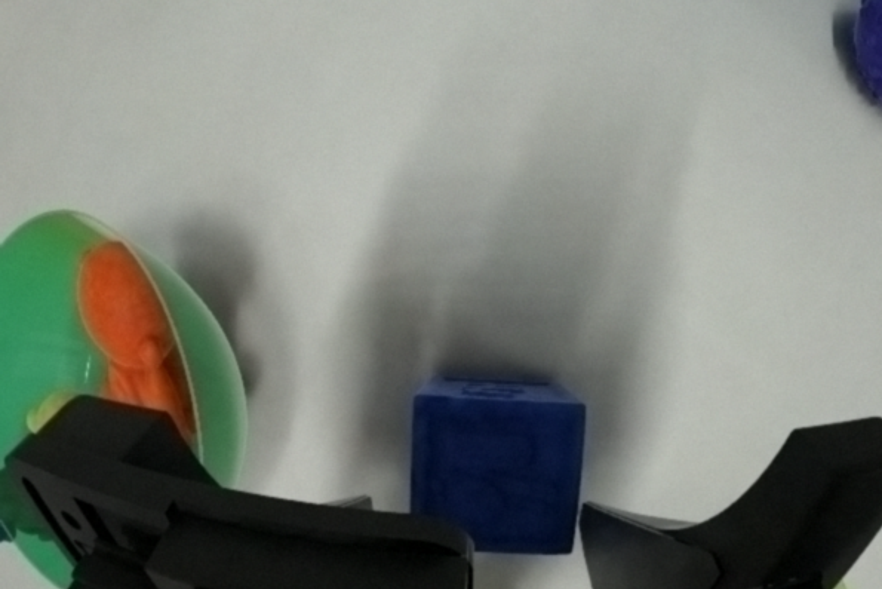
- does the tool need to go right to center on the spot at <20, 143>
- no
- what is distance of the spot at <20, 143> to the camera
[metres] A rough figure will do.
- That's 0.22 m.
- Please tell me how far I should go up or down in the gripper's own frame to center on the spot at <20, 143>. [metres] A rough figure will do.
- That's 0.14 m up, gripper frame.
